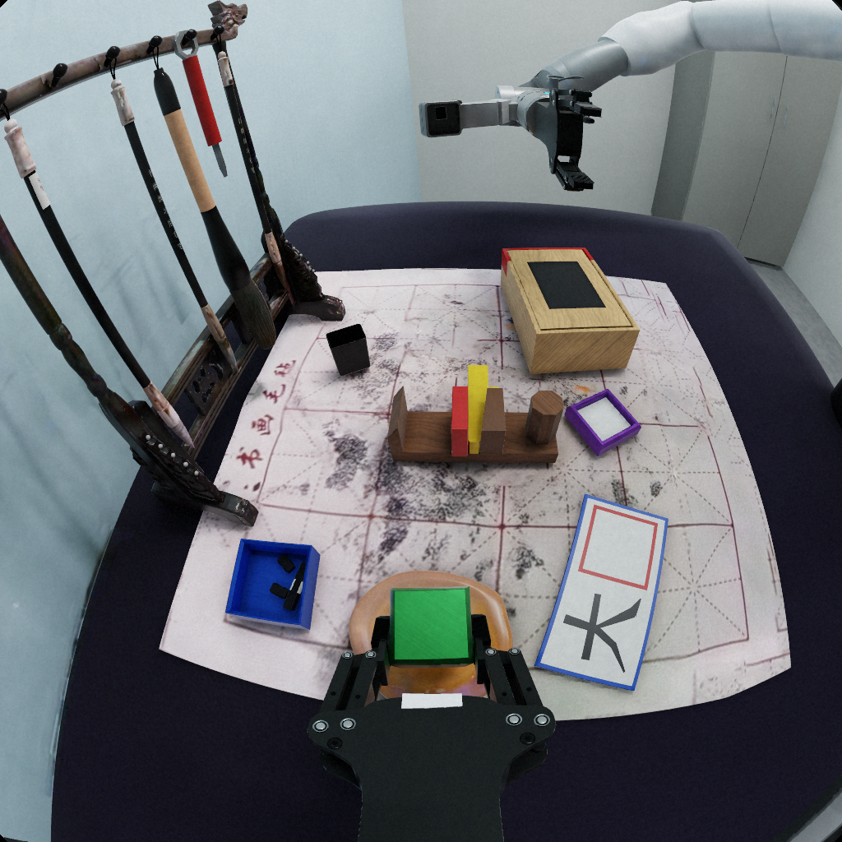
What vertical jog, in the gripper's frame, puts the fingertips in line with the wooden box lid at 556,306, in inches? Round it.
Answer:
Up: 7 inches.
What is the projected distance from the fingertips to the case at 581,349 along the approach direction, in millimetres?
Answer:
206 millimetres.
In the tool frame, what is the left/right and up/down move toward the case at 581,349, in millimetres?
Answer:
Right: 141 millimetres, then up: 126 millimetres.
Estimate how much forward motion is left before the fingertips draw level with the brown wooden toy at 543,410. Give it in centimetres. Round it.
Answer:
13 centimetres.
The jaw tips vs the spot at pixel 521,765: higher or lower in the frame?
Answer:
Higher.
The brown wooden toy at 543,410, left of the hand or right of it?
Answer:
Right.
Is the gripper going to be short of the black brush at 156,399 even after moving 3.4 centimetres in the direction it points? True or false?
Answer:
True.
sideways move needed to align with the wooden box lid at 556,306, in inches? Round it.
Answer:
Right: 5 inches.
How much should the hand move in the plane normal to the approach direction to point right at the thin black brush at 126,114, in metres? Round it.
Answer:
Left: 0.19 metres, then up: 0.29 metres.
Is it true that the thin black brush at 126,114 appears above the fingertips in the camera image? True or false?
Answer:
True.
